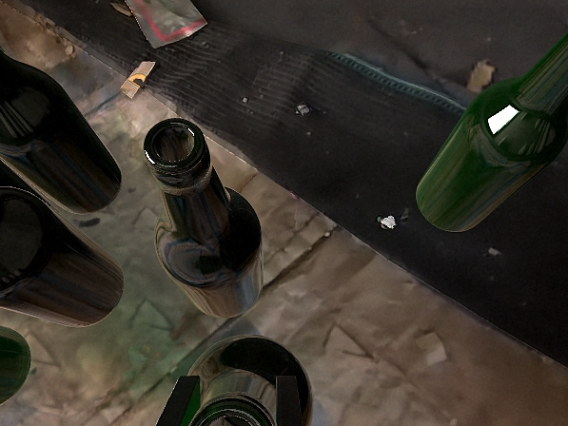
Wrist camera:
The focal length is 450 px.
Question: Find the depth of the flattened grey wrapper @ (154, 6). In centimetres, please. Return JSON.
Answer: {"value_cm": 53.1}

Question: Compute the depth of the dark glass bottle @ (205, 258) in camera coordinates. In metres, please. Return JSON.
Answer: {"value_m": 0.261}

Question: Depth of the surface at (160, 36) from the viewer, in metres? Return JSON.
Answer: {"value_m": 0.517}

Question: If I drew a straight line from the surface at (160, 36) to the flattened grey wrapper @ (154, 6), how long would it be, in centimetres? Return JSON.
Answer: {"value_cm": 4.5}

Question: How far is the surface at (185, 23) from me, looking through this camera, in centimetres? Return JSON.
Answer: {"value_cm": 52.4}

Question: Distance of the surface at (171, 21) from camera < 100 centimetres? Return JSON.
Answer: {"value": true}

